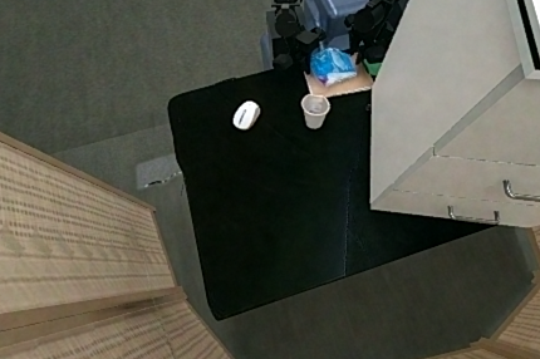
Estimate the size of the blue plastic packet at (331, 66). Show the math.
Physical size ≈ 12.6 cm
Edges: (315, 73), (350, 58)
Size in pixels = √((350 - 315)² + (73 - 58)²) = 38 px
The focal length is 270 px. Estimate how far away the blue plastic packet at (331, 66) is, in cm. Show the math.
Depth = focal length · physical size / size in pixels = 270 · 12.6 / 38 = 89.5 cm
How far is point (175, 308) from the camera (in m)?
1.146
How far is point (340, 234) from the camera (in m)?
0.714
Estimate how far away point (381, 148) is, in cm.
65.8
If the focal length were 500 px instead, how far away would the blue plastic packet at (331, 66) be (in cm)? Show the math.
Depth = focal length · physical size / size in pixels = 500 · 12.6 / 38 = 165.8 cm
